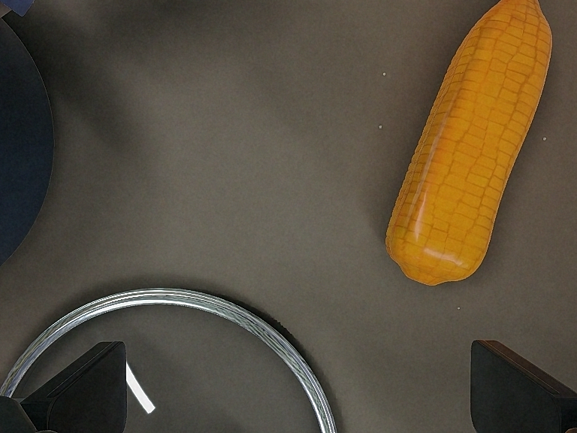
Prompt: For point (525, 247) and point (498, 93), whose distance to the camera is larger? Tell me briefly.
Response: Point (525, 247) sits farther back.

Prompt: Depth of point (376, 179) minus depth of the corn near (454, 219)? Tell me briefly.
Response: I'd say 3.8 cm.

Prompt: Measure the straight-line distance from point (376, 179) to point (498, 93). Tell me briefly.
Response: Around 6.6 cm, point to point.

Prompt: Camera distance of point (262, 338)? Tell me briefly.
Response: Looks like 21.6 cm.

Prompt: From where this photo was taken, how far away is point (209, 16)? Tell me briefly.
Response: About 22.6 cm.

Prompt: i need the depth for point (303, 196)
Tell me briefly.
Response: About 22.7 cm from the camera.

Prompt: Say the depth of point (539, 152). Tell me briefly.
Response: 22.5 cm or so.

